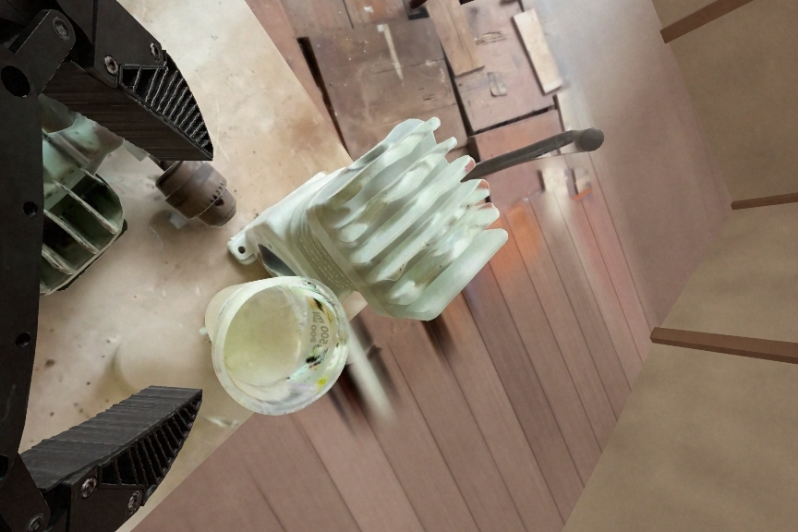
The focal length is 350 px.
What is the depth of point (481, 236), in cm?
23.4
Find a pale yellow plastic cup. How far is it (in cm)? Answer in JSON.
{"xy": [255, 343], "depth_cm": 27.7}
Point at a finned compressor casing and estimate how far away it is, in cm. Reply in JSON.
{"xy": [352, 226], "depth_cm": 18.2}
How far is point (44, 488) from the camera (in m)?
0.089
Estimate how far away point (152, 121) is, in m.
0.126
